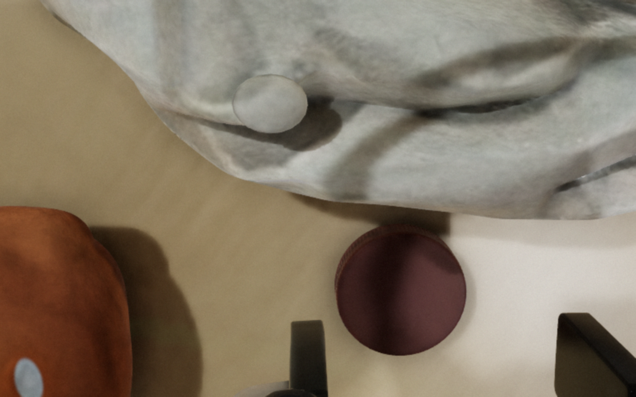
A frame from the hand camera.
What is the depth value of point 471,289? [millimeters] approx. 222 mm
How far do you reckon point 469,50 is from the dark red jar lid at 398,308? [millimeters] approx. 90 mm
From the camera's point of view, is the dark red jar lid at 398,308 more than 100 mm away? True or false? true
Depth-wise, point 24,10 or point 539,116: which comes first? point 539,116
